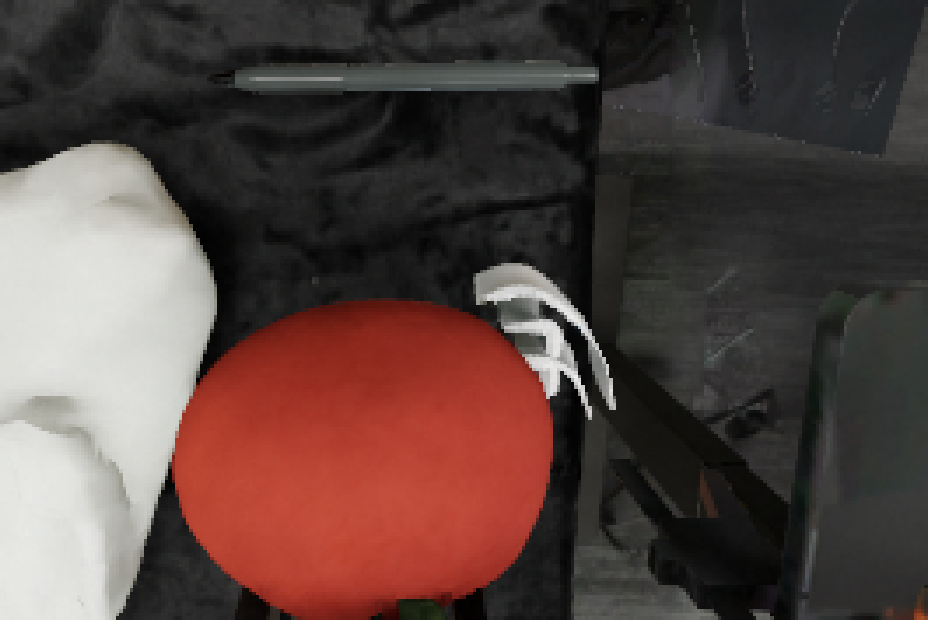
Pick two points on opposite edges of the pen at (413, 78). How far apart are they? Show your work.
True span ≈ 14.4 cm
Edges: (207, 78), (598, 78)
Apparent span = 598 - 207 = 391 px
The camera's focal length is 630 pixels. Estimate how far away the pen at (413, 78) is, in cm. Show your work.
Distance = focal length × true span / apparent span = 630 × 14.4 / 391 = 23.2 cm
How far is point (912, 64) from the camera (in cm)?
112.5
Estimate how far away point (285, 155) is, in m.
0.244
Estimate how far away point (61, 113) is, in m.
0.240
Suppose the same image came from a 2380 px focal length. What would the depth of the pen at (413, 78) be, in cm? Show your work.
Distance = focal length × true span / apparent span = 2380 × 14.4 / 391 = 87.7 cm
